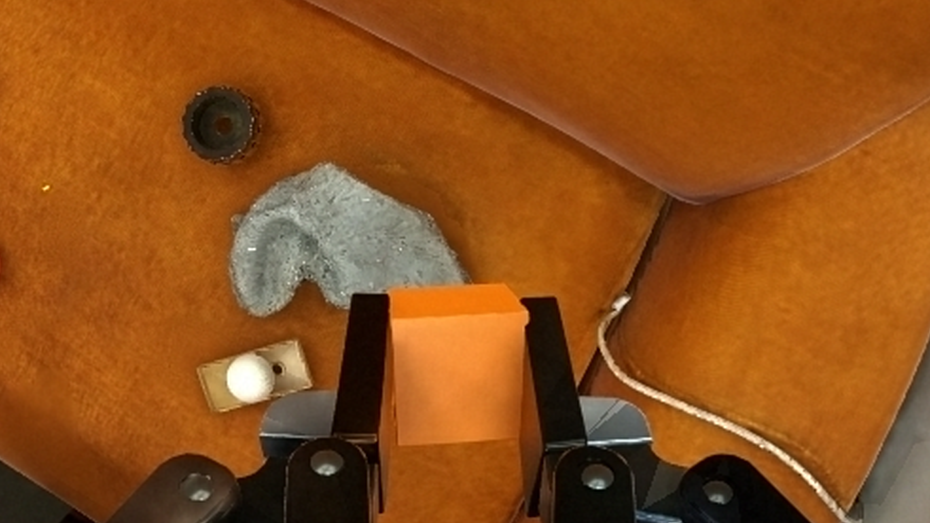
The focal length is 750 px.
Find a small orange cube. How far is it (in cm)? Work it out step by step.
Pixel: (466, 376)
Edges: (392, 367), (522, 361)
Apparent size = √((522 - 392)² + (367 - 361)²) = 130 px
Actual size ≈ 2.4 cm
Depth = focal length · actual size / apparent size = 750 · 2.4 / 130 = 13.8 cm
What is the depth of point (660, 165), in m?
0.49
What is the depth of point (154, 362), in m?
0.58
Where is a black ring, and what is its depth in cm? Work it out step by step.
Pixel: (216, 103)
Edges: (195, 97), (251, 154)
Apparent size = √((251 - 195)² + (154 - 97)²) = 80 px
Actual size ≈ 6.2 cm
Depth = focal length · actual size / apparent size = 750 · 6.2 / 80 = 58.1 cm
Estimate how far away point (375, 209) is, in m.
0.51
